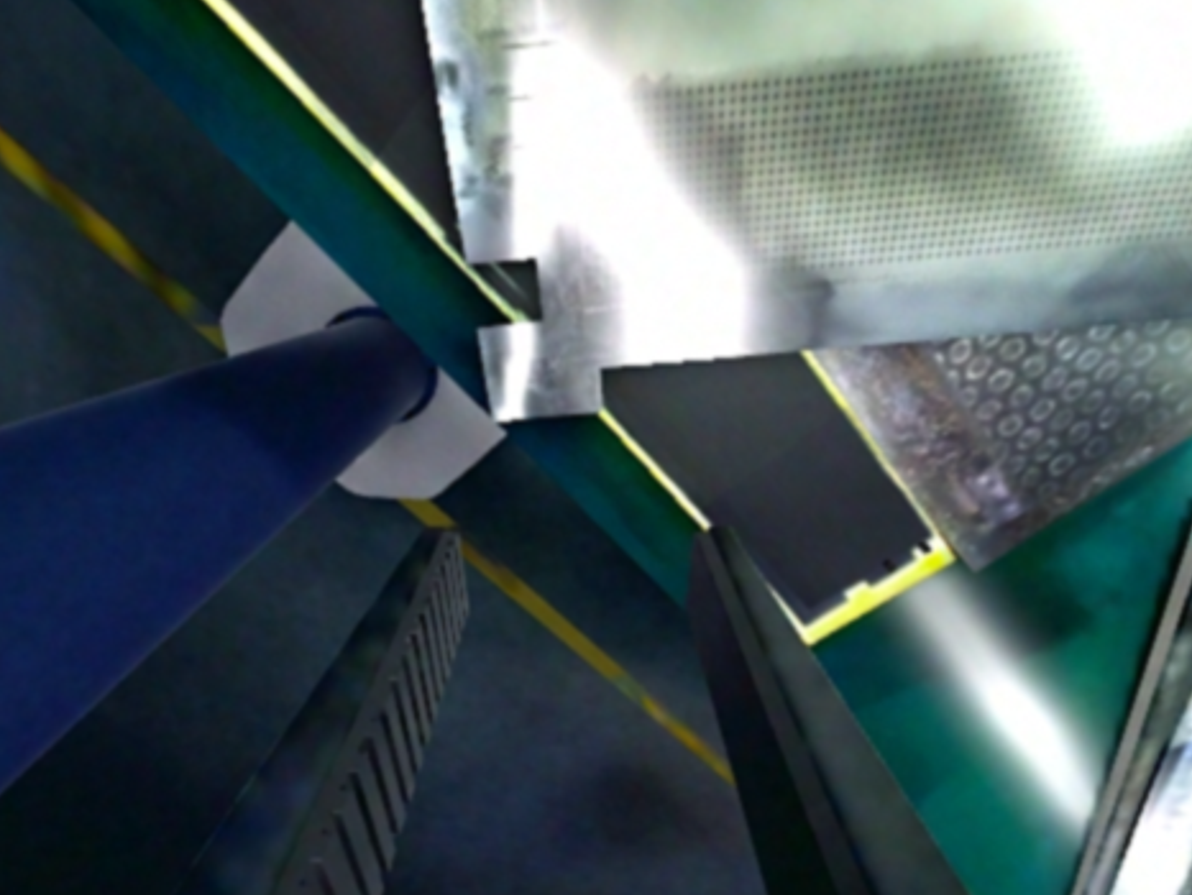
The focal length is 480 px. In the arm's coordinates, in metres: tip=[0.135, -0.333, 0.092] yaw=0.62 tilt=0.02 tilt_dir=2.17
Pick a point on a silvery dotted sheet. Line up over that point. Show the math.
Silvery dotted sheet: at (1070, 415)
Going straight down, the gripper lands at: (578, 439)
Offset right in the image ≈ 0.170 m
Offset up in the image ≈ 0.009 m
Image right, in the arm's axes = (cos(yaw), sin(yaw)) = (cos(0.62), sin(0.62)) = (0.814, 0.581)
Image up, in the arm's axes = (-sin(yaw), cos(yaw)) = (-0.581, 0.814)
Move = offset right × image right + offset up × image up = 0.170 × (0.814, 0.581) + 0.009 × (-0.581, 0.814) = (0.133, 0.106) m
Goal = tip + move = (0.135, -0.333) + (0.133, 0.106) = (0.268, -0.227) m
Distance to move = √(0.133² + 0.106²) = 0.170 m
Lined up to begin with (within 0.02 m)? 0.170 ≥ 0.02, so no
